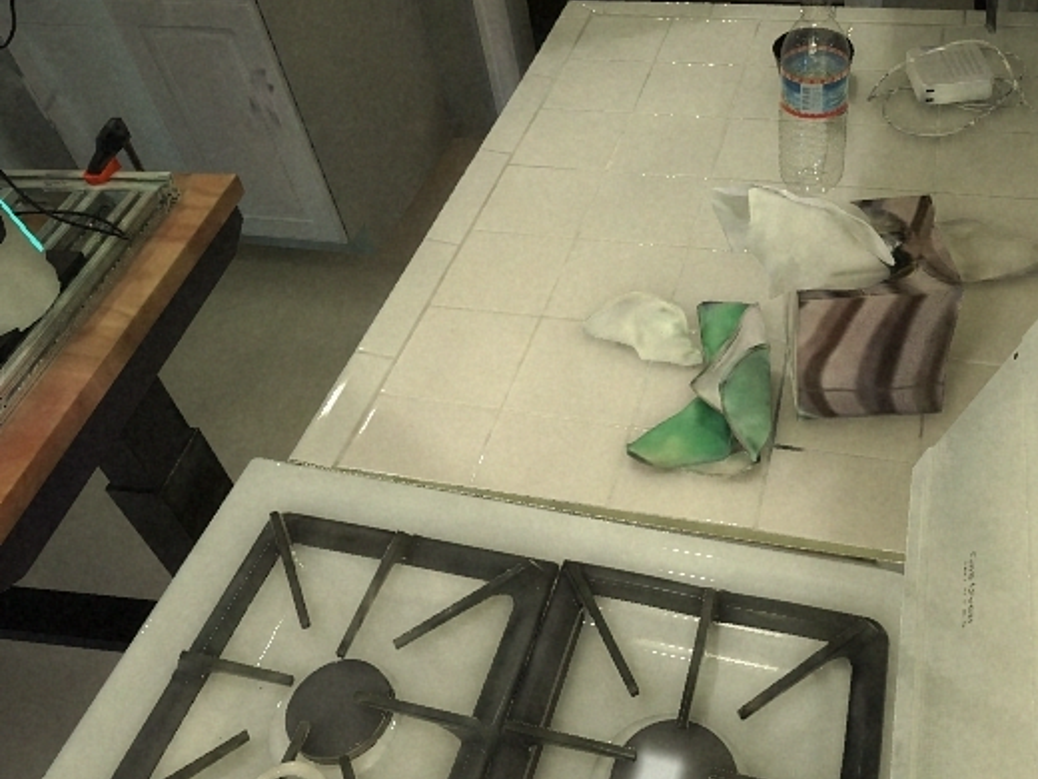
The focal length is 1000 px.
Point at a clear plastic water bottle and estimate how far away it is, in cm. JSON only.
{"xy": [815, 58], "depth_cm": 86.9}
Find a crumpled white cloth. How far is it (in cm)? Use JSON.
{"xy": [627, 316], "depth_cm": 84.9}
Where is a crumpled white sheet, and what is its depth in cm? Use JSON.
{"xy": [849, 244], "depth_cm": 66.9}
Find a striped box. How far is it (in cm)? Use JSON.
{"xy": [867, 330], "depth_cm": 70.8}
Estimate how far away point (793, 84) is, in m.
0.894
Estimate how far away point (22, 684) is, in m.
1.707
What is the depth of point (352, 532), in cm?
74.0
